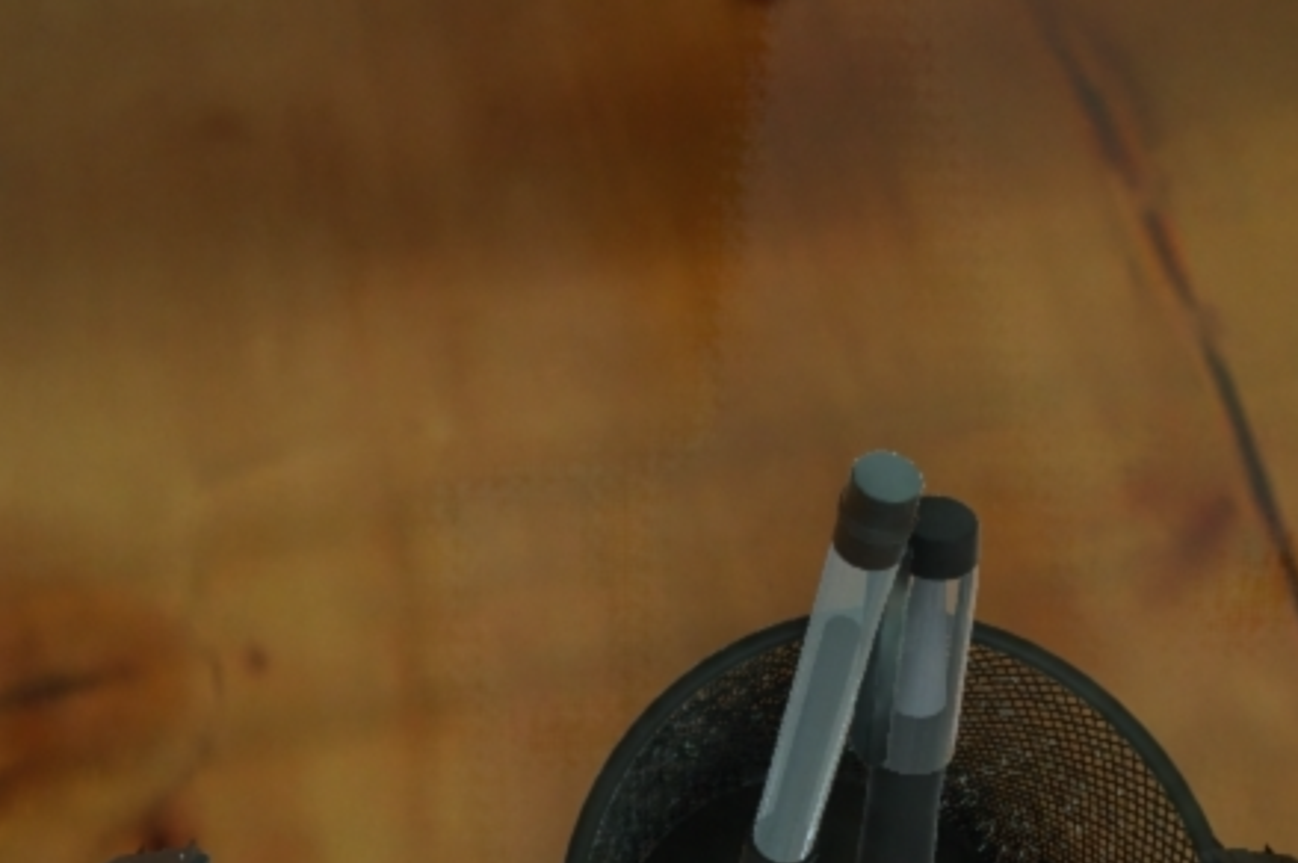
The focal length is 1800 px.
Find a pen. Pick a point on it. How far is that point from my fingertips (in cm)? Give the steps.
Where the fingertips would meet: at (697, 854), depth: about 19.5 cm
Pen: at (903, 648), depth: about 24.3 cm
Ahead = object depth - fingertip depth = 24.3 - 19.5 = 4.8 cm
Right of the fingertips: about 2.9 cm
Down from the fingertips: about -1.5 cm
Distance = sqrt(ahead^2 + right^2 + down^2) = sqrt(4.8^2 + 2.9^2 + (-1.5)^2) = 5.8 cm
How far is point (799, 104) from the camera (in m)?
0.405
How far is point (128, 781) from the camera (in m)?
0.345
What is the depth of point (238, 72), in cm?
40.5
